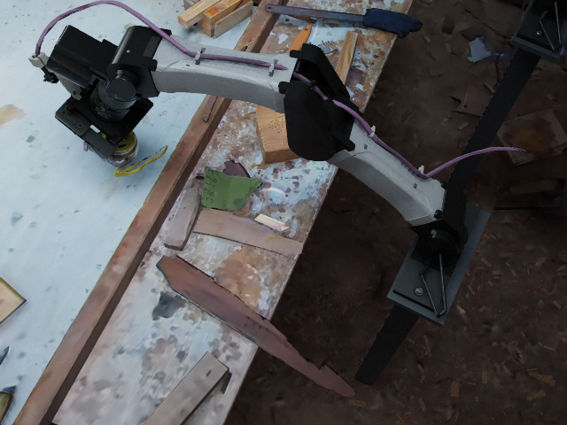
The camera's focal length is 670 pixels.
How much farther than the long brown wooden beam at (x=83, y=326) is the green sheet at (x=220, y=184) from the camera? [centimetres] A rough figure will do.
Around 16 centimetres deeper.
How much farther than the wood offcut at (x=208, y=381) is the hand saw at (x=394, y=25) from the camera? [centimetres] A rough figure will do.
Around 35 centimetres deeper.
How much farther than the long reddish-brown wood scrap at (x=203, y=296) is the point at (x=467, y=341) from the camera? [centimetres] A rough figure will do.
Around 81 centimetres deeper.
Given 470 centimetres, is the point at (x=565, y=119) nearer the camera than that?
Yes.
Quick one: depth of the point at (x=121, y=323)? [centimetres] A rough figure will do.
Approximately 104 centimetres.
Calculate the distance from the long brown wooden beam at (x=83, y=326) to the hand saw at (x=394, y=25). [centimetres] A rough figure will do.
About 82 centimetres apart.
